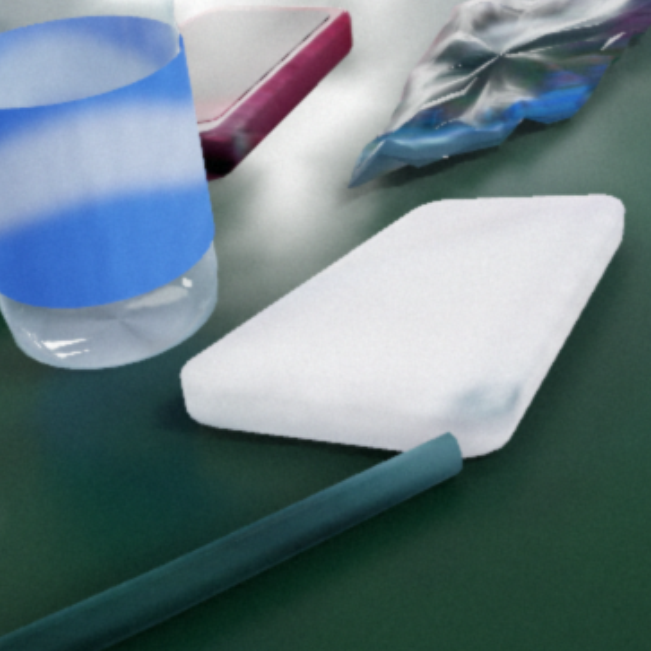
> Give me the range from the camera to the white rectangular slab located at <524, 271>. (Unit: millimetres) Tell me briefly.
304 mm or so.
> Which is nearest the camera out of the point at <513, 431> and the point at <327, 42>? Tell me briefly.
Going with the point at <513, 431>.
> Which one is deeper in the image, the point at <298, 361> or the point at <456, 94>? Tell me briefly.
Looks like the point at <456, 94>.
